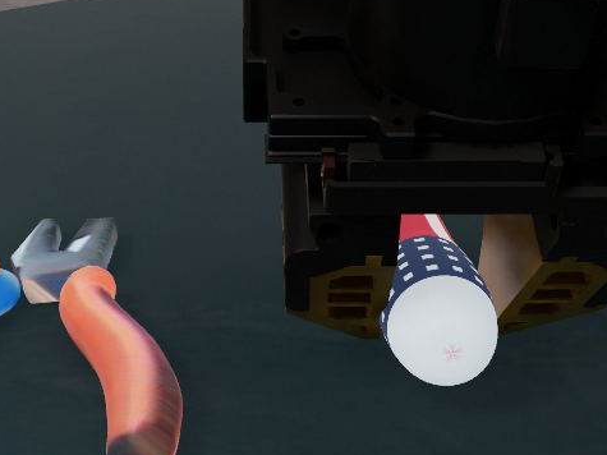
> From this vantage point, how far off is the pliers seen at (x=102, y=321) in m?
roughly 0.330m
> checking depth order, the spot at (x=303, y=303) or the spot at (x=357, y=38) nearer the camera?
the spot at (x=357, y=38)
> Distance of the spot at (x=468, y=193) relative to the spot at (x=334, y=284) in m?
roughly 0.051m
